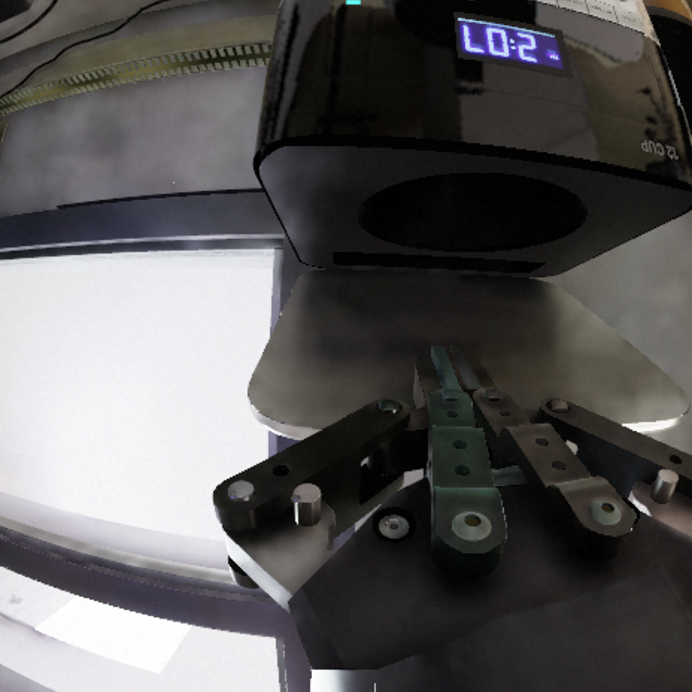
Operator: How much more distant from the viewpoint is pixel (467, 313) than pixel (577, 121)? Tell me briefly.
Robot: It's 0.121m deeper.
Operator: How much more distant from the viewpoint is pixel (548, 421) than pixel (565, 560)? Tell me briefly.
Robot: It's 0.045m deeper.
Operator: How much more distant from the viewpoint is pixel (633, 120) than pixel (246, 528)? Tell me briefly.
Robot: It's 0.052m deeper.
